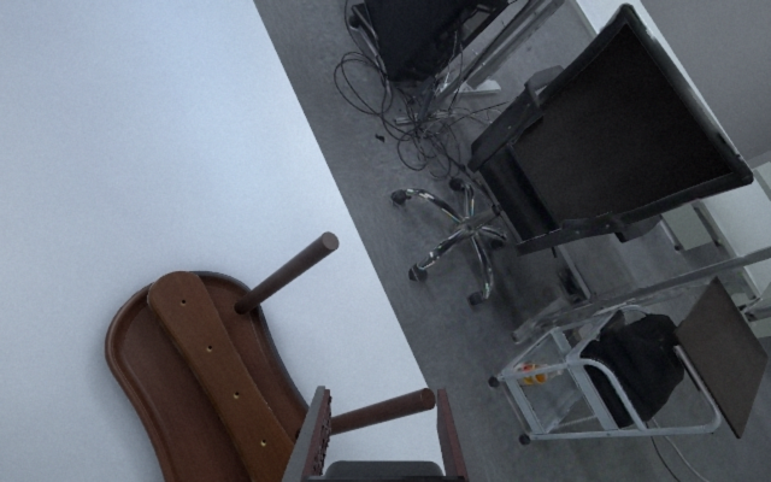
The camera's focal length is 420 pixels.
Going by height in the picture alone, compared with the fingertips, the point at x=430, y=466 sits lower.
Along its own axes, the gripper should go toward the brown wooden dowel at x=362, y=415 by 1.8 cm to the left and 9.2 cm down.
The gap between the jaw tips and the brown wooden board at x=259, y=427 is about 23.0 cm.
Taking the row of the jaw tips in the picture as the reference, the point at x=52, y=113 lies above it.
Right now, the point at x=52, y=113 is 44.2 cm from the gripper tips.
